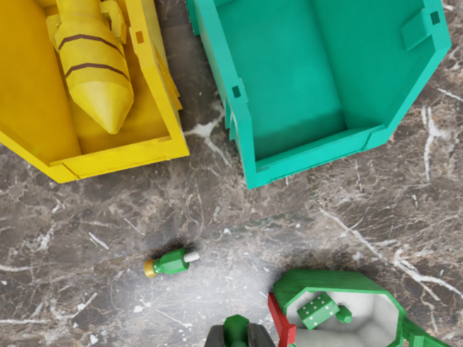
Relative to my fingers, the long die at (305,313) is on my right.
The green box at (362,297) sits 17.3 cm from the gripper's fingertips.
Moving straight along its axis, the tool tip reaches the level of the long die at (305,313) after 7.5 cm.
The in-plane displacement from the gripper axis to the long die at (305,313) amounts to 7.5 cm to the right and 7.2 cm down.
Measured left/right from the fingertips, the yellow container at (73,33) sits 11.5 cm to the left.
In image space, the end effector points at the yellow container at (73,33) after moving up.
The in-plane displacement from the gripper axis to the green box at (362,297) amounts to 13.6 cm to the right and 6.3 cm down.
